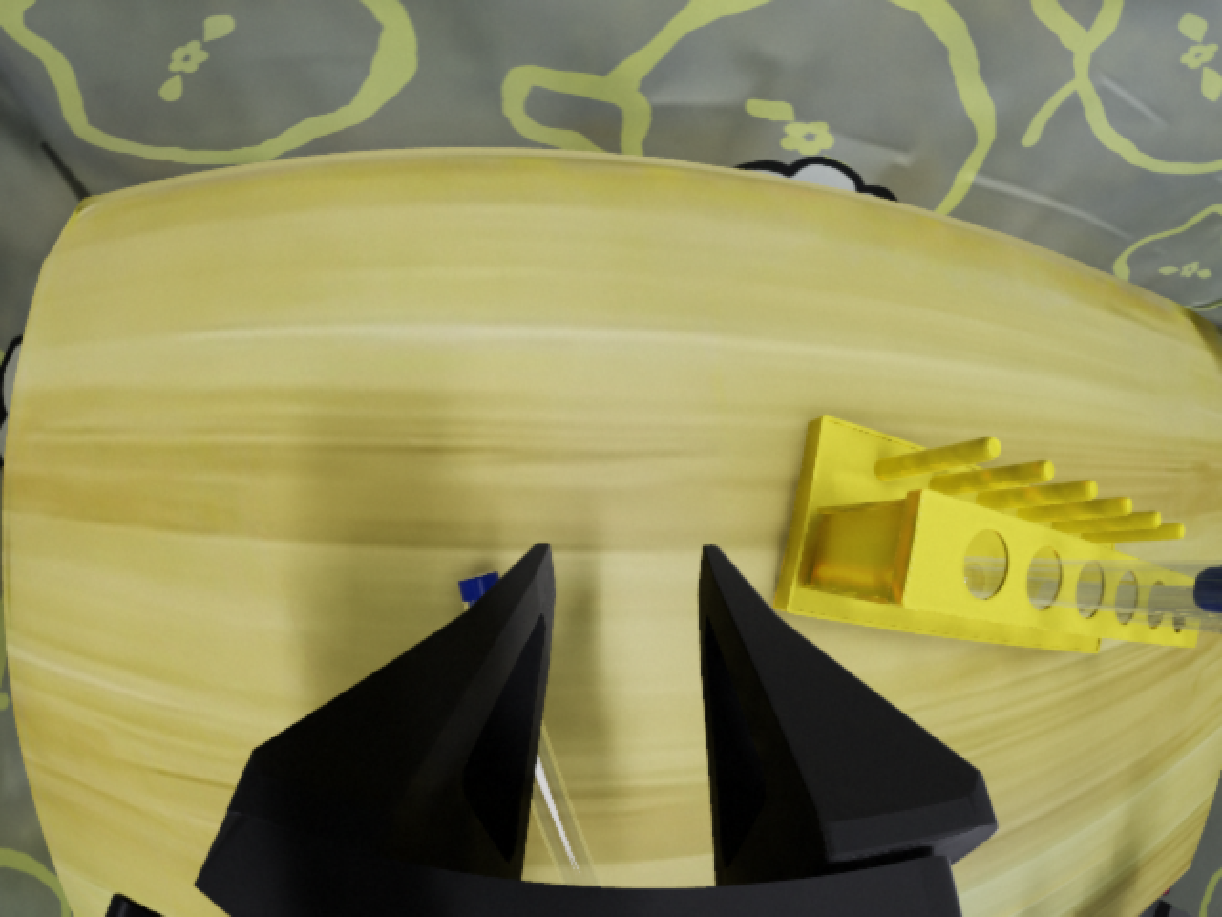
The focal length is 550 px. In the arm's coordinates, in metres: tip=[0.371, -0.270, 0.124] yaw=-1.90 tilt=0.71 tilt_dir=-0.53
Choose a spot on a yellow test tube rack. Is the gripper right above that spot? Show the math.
Yellow test tube rack: pixel (888, 547)
Where the gripper would land: (588, 549)
Error right in the picture ≈ 0.090 m
Error up in the picture ≈ 0.001 m
Picture right, in the arm's axes = (cos(yaw), sin(yaw)) = (cos(-1.90), sin(-1.90)) = (-0.323, -0.946)
Picture up, in the arm's axes = (-sin(yaw), cos(yaw)) = (0.946, -0.323)
Move = error right × picture right + error up × picture up = 0.090 × (-0.323, -0.946) + 0.001 × (0.946, -0.323) = (-0.028, -0.085) m
Goal = tip + move = (0.371, -0.270) + (-0.028, -0.085) = (0.343, -0.355) m
Length of the move = √((-0.028)² + (-0.085)²) = 0.089 m
Lined up (within 0.02 m)? 0.089 ≥ 0.02, so no
